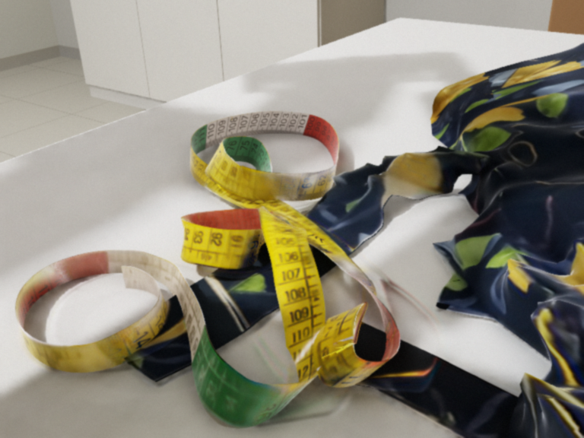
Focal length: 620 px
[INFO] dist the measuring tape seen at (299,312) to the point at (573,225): 5.4 inches
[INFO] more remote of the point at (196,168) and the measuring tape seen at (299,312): the point at (196,168)
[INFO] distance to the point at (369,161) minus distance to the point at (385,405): 7.8 inches
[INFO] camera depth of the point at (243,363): 9.8 inches
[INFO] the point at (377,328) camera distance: 10.5 inches
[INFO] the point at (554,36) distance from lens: 29.2 inches
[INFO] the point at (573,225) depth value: 11.5 inches
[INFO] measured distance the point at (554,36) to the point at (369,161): 17.6 inches
